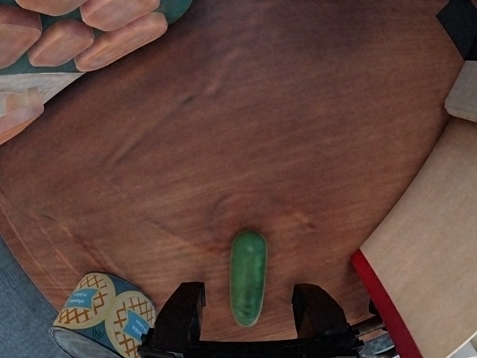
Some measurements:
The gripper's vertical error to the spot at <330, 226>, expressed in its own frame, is 3.3 centimeters up.
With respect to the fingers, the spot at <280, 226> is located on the right.
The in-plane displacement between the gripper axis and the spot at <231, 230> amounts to 1.0 centimeters left and 3.2 centimeters up.
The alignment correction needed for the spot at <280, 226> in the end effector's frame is 1.6 centimeters right and 3.4 centimeters up.
